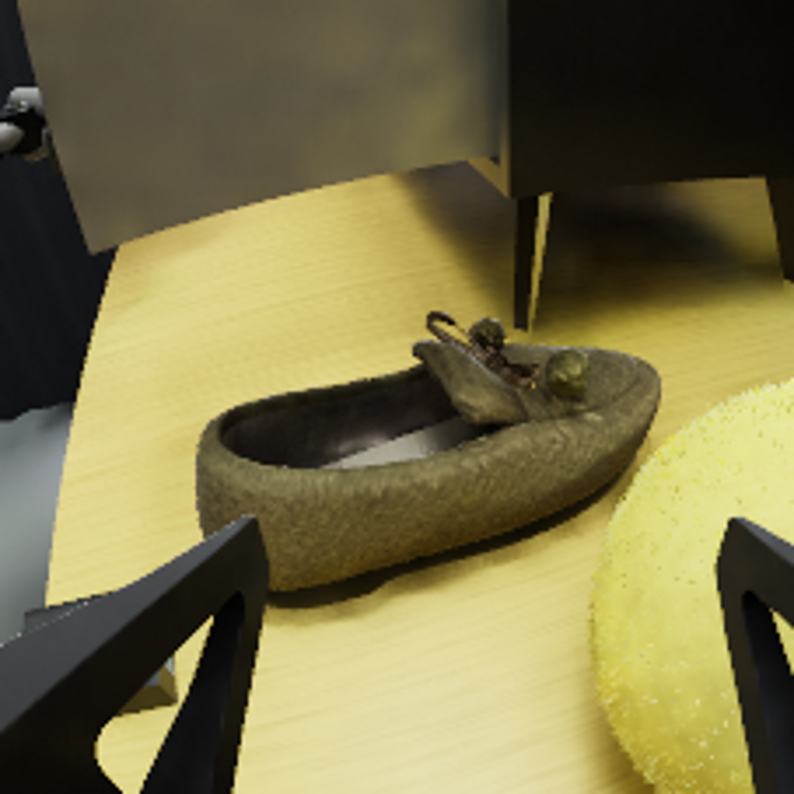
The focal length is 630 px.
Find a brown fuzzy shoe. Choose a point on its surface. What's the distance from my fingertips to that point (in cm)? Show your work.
Where the fingertips would meet: pixel (494, 545), depth ≈ 11.7 cm
Brown fuzzy shoe: pixel (491, 470), depth ≈ 26.4 cm
Ahead = object depth - fingertip depth = 26.4 - 11.7 = 14.7 cm
Right of the fingertips ≈ 0.2 cm
Down from the fingertips ≈ -1.0 cm
Distance = √(ahead² + right² + down²) = √(14.7² + 0.2² + (-1.0)²) = 14.7 cm
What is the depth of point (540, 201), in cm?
38.6
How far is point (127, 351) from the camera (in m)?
0.438
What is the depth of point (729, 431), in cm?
18.3
